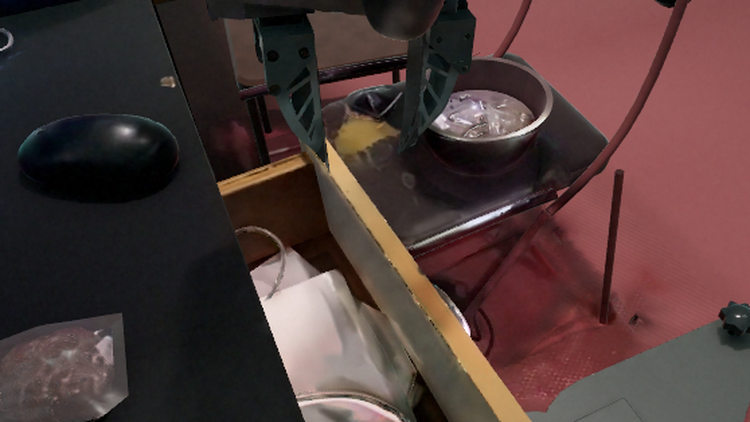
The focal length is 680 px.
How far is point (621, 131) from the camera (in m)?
1.012
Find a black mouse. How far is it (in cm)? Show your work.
Pixel: (139, 159)
Opposite edges: (17, 153), (178, 153)
Size in pixels = 178 − 17 = 161 px
Physical size ≈ 9.7 cm
Depth = focal length × physical size ÷ size in pixels = 680 × 9.7 ÷ 161 = 41.0 cm
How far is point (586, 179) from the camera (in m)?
1.034
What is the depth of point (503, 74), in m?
1.057
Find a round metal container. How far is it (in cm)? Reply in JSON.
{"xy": [493, 69], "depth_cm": 105.8}
